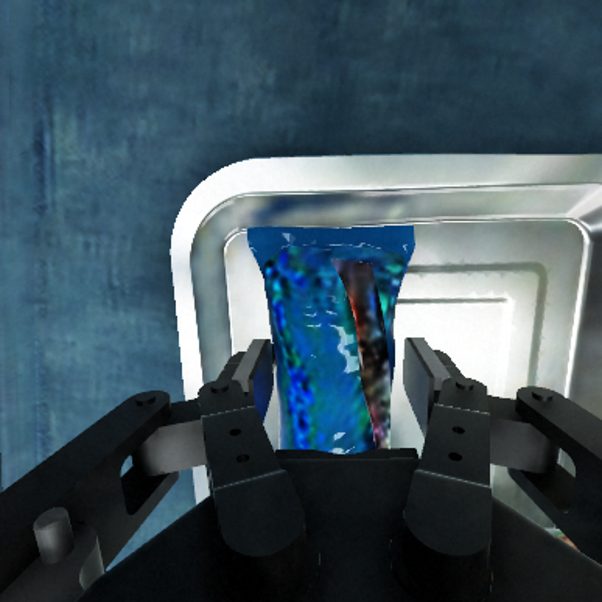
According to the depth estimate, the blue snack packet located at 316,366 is 14 centimeters from the camera.
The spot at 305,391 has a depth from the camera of 14 centimeters.
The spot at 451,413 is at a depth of 9 centimeters.
